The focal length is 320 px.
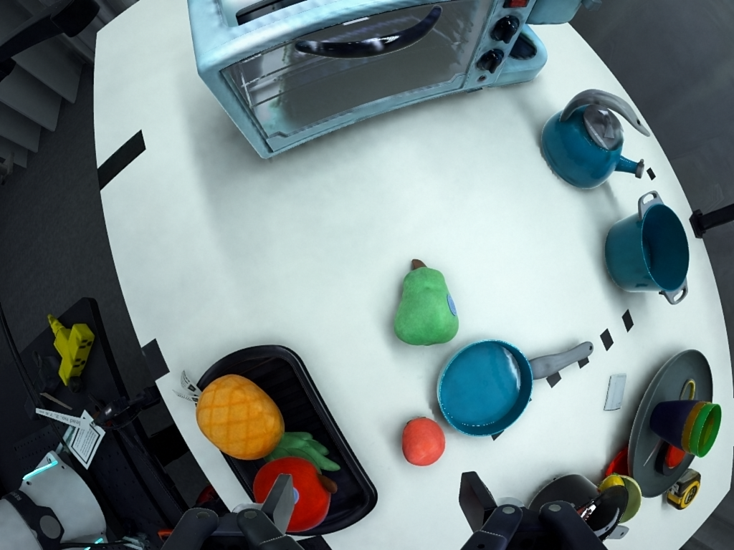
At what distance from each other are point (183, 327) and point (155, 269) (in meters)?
0.093

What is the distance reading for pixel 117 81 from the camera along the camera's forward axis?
1.360ft

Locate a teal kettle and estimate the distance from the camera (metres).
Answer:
(573, 146), 0.323 metres

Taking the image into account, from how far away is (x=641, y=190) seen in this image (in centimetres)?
36.8

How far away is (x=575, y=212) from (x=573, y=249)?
5.3cm

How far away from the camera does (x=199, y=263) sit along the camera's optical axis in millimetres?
373

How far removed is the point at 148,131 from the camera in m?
0.397

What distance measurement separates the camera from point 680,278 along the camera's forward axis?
0.281m

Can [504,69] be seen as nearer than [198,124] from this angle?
Yes

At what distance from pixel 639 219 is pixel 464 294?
0.249 meters

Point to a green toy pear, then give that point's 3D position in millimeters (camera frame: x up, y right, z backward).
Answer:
(433,323), at (-46, 63, -298)

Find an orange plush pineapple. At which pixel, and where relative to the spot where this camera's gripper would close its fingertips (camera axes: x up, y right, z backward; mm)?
(225, 417), offset (-29, -144, -124)

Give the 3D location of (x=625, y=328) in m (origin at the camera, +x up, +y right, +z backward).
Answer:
(-0.076, 0.369, -0.350)

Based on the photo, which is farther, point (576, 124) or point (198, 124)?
point (198, 124)

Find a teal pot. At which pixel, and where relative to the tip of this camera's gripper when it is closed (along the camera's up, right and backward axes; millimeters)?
(657, 257), offset (137, 428, -190)

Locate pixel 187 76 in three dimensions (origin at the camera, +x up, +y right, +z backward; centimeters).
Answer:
(33.2, -30.0, -40.5)

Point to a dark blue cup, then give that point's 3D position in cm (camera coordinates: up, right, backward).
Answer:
(671, 421), at (-20.5, 42.5, -26.9)

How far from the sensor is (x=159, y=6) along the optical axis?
0.435m

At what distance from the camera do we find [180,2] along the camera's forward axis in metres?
0.432

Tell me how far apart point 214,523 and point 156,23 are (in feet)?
2.678

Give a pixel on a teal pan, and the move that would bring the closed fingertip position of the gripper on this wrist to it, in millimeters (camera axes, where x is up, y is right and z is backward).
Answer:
(498, 381), offset (-16, 152, -198)

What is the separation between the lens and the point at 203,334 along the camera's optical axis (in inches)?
14.34

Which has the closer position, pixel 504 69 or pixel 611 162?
pixel 611 162
